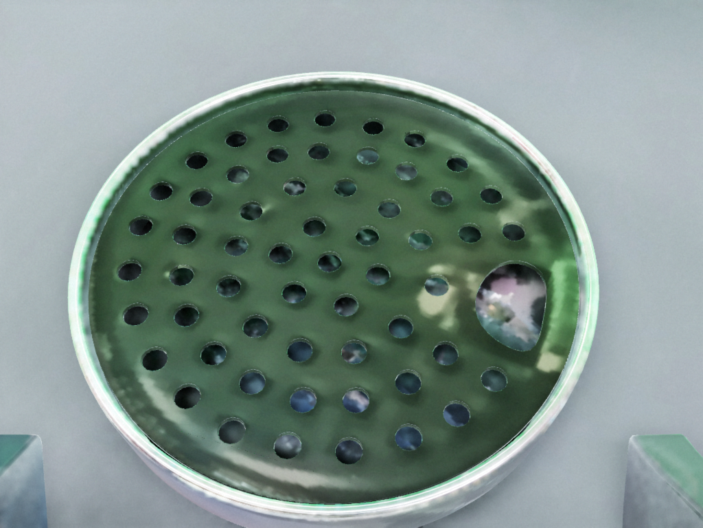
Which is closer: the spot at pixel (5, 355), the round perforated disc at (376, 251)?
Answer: The round perforated disc at (376, 251)
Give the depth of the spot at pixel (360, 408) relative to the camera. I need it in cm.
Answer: 14.2 cm
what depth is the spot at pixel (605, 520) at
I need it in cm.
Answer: 15.2 cm
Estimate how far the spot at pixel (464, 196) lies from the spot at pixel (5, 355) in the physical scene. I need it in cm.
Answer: 9.9 cm
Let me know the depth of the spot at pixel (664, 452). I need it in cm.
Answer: 11.3 cm
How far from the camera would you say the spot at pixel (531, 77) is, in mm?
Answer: 217 mm
